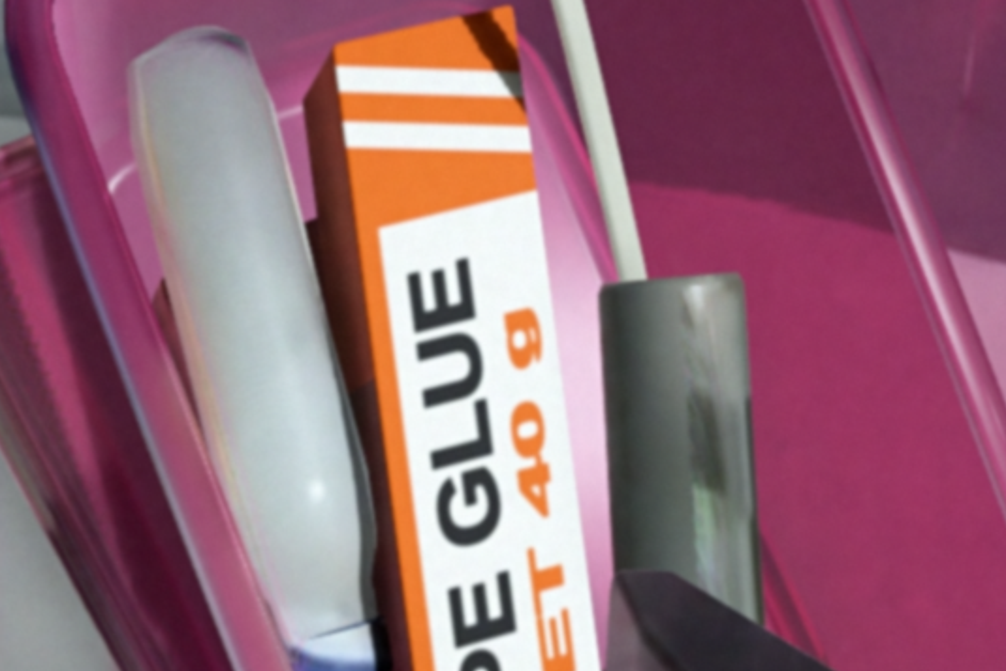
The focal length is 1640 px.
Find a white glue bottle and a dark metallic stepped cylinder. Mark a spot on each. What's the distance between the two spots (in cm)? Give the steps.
White glue bottle: at (204, 198), depth ≈ 23.3 cm
Dark metallic stepped cylinder: at (649, 418), depth ≈ 22.8 cm
Offset in the image plane ≈ 7.0 cm
Depth offset = 23.3 − 22.8 = 0.5 cm
Total distance = √(offset in the image plane² + depth offset²) = √(7.0² + 0.5²) = 7.0 cm
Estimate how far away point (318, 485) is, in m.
0.234
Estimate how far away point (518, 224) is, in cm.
23.7
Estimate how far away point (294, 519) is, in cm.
23.3
